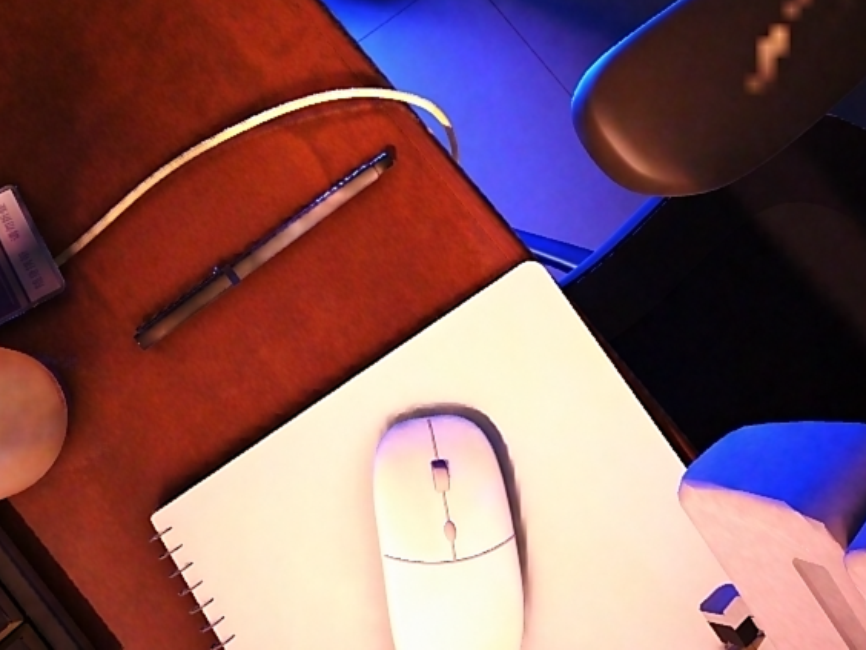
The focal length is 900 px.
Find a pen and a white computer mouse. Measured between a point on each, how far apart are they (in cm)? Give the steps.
Pen: at (158, 326), depth ≈ 41.0 cm
White computer mouse: at (466, 546), depth ≈ 38.0 cm
Gap in the image plane ≈ 16.1 cm
Depth gap = 41.0 − 38.0 = 3.0 cm
Distance = √(gap in the image plane² + depth gap²) = √(16.1² + 3.0²) = 16.4 cm
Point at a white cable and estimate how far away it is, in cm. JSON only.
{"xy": [180, 159], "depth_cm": 42.8}
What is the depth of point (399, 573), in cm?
37.5
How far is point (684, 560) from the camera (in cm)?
40.8
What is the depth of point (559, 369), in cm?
42.3
